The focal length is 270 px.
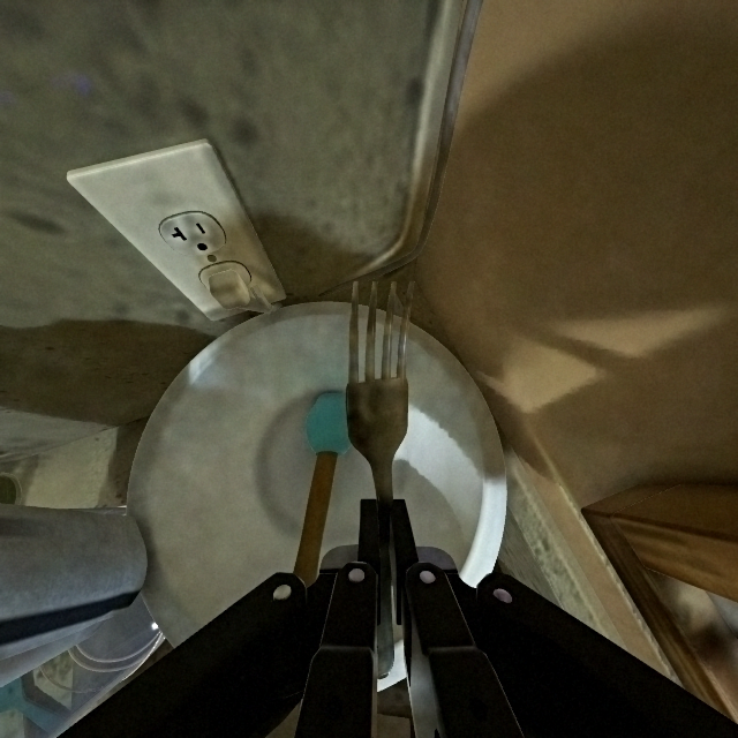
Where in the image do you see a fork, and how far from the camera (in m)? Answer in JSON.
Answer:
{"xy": [381, 422], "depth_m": 0.107}

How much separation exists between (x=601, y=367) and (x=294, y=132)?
7.90 inches

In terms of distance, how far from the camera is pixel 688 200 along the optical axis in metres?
0.080

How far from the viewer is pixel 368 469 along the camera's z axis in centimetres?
31.5

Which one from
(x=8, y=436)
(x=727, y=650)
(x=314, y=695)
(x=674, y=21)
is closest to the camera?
(x=314, y=695)

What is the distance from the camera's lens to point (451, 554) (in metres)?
0.190

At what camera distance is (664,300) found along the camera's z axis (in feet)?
0.307

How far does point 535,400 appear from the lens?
17.6 centimetres

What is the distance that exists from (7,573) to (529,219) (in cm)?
28.0

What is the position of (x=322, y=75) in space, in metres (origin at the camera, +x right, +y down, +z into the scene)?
(-0.023, -0.146, 0.132)

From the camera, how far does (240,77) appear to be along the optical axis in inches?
4.84

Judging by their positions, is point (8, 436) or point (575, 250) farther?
point (8, 436)

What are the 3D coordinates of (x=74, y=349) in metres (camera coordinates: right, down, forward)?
(-0.245, -0.016, 0.220)

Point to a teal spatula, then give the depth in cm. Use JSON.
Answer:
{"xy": [318, 426], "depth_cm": 29.1}

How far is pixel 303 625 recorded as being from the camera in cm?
6.4

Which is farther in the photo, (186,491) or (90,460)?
(90,460)

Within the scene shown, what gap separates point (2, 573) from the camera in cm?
10.7

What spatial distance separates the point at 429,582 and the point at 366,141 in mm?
220
